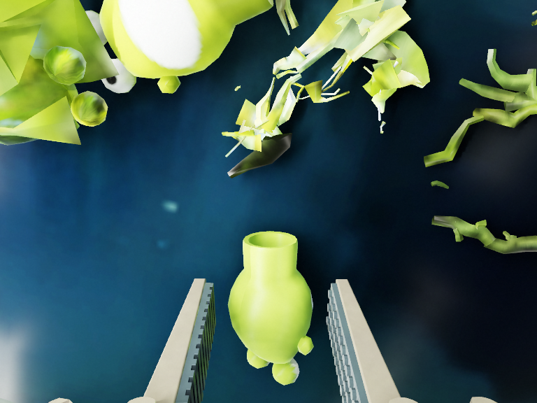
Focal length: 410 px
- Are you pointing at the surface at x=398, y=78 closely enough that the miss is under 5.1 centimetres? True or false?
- false
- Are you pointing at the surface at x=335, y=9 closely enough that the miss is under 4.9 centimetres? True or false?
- false
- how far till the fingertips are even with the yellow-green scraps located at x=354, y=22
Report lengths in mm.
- 8 millimetres
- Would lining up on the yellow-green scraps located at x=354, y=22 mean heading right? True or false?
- true
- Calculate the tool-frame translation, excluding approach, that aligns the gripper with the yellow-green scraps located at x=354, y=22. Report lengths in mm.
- right: 25 millimetres, then up: 98 millimetres
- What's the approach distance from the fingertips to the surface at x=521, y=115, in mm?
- 11 millimetres
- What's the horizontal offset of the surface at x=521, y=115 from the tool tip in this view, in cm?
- right: 8.6 centimetres
